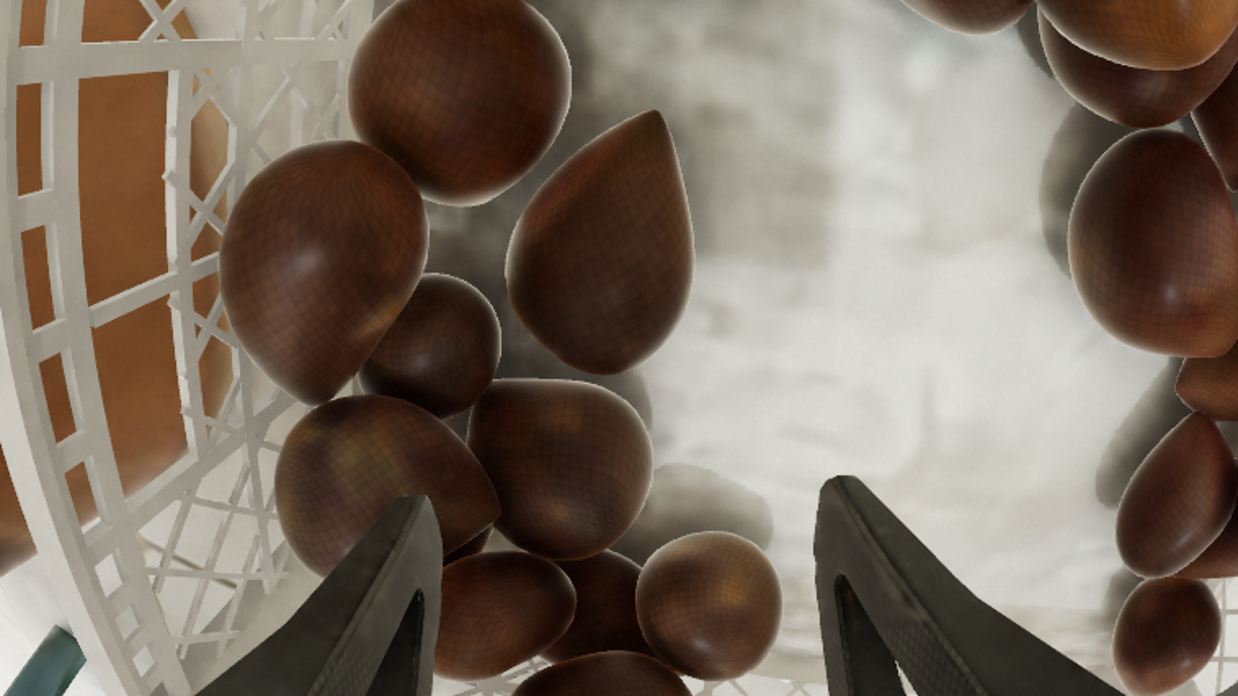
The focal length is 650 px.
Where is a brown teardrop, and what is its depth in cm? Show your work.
Pixel: (618, 299)
Opposite edges: (576, 152), (626, 372)
Span in the image = √((626 − 576)² + (372 − 152)²) = 226 px
Actual span ≈ 5.4 cm
Distance from the camera = focal length × actual span ÷ span in the image = 650 × 5.4 ÷ 226 = 15.5 cm
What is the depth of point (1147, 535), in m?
0.15
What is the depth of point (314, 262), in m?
0.13
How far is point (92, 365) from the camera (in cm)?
10.6
